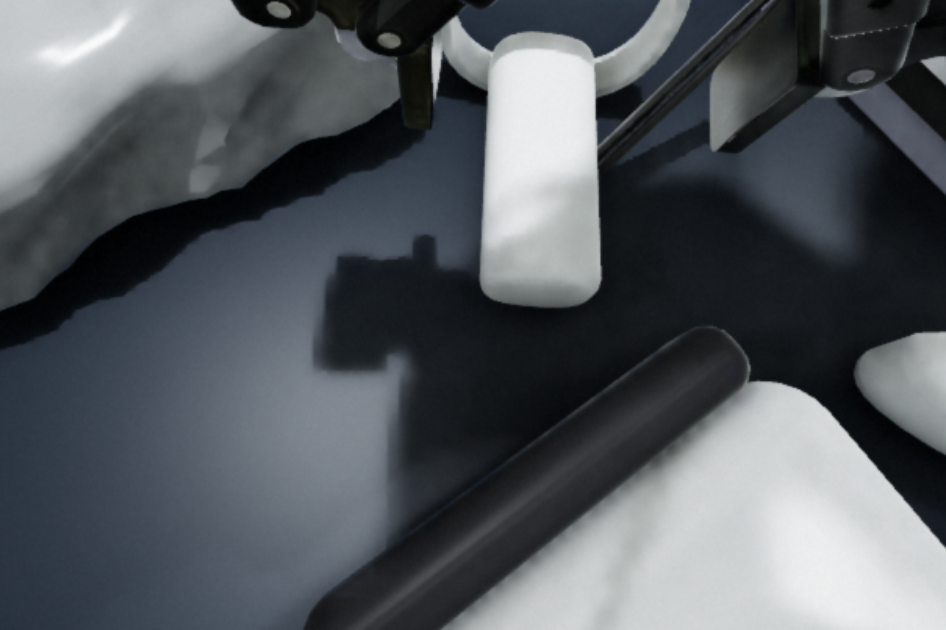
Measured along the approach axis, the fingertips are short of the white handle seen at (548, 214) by 4.8 cm.
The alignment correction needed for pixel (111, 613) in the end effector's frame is 13.2 cm to the left and 13.8 cm down.
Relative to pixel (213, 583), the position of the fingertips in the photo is higher.
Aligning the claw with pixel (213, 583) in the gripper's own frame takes 10.3 cm to the left and 13.1 cm down.
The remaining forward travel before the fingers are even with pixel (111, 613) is 4.6 cm.
